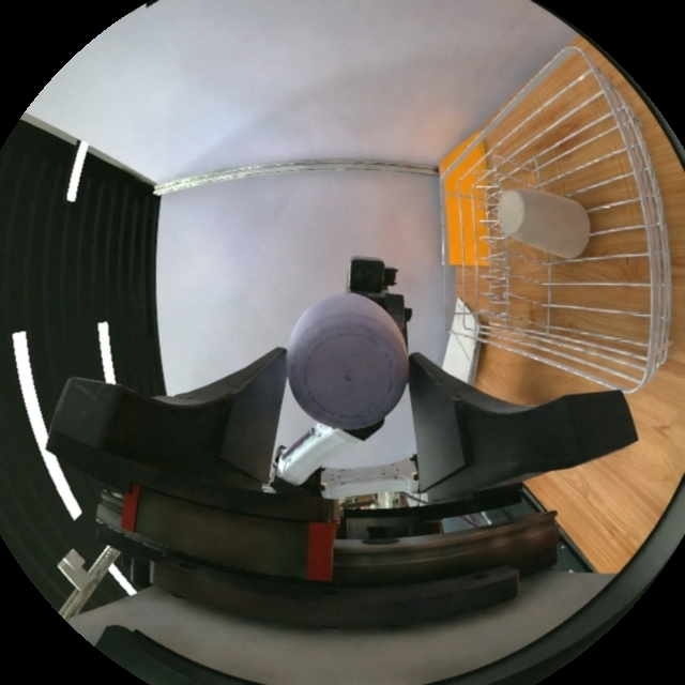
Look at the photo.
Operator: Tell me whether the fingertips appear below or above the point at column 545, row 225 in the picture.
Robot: below
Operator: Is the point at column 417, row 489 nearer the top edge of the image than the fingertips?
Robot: no
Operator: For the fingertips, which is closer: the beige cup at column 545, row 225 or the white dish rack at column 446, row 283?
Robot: the beige cup
